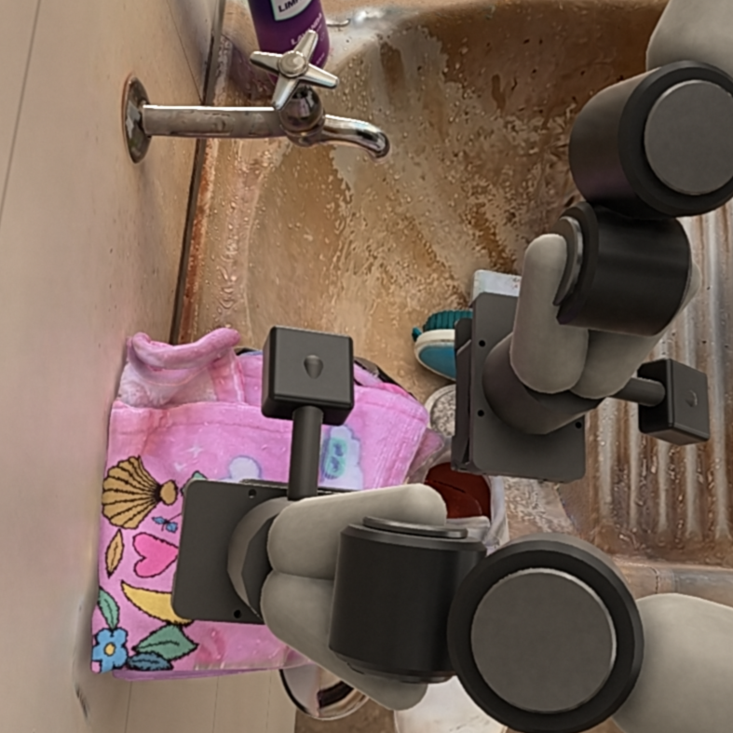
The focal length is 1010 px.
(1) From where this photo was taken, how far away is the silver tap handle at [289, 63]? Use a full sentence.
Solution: Judging by eye, the silver tap handle at [289, 63] is 560 mm from the camera.
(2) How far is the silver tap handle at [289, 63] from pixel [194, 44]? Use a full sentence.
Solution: The distance of the silver tap handle at [289, 63] from pixel [194, 44] is about 241 mm.
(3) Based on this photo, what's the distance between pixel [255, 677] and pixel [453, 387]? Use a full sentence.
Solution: The straight-line distance between pixel [255, 677] and pixel [453, 387] is 461 mm.
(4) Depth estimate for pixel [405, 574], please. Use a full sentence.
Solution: Pixel [405, 574] sits 368 mm from the camera.
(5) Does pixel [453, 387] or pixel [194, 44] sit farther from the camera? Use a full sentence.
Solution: Comparing how far pixel [453, 387] and pixel [194, 44] are from the camera, the farther is pixel [453, 387].
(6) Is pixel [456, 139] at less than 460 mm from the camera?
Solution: no
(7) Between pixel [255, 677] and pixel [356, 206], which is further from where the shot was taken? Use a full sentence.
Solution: Between pixel [255, 677] and pixel [356, 206], the one that lies farther from the camera is pixel [255, 677].
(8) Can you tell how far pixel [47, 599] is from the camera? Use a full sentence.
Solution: Pixel [47, 599] lies at roughly 507 mm from the camera.
